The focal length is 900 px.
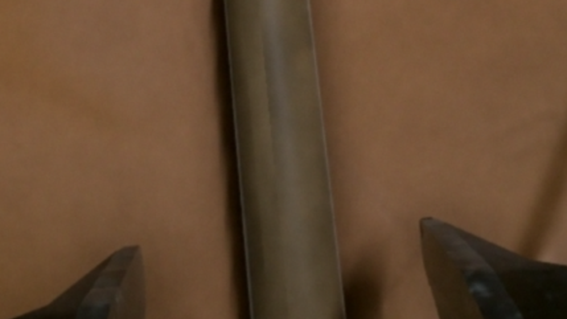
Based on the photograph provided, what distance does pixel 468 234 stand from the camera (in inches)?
5.11

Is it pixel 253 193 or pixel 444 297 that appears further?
pixel 253 193

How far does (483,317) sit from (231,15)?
6.9 cm

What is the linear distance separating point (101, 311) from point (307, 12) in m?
0.064

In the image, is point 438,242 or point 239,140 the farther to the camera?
point 239,140

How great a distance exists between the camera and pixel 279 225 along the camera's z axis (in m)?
0.145

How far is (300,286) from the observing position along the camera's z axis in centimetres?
14.6

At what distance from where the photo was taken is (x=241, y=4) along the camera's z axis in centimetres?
14.3

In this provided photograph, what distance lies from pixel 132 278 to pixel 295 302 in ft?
0.102

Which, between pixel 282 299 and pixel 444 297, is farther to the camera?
pixel 282 299

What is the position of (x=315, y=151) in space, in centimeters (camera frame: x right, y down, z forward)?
(0.5, -0.1, 14.7)

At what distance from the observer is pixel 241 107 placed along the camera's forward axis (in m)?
0.146

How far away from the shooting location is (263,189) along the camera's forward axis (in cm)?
14.6

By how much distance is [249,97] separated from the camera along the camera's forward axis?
5.69 inches

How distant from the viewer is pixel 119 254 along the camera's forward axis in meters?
0.132

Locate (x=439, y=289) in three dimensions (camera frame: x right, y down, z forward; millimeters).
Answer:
(22, 18, 127)
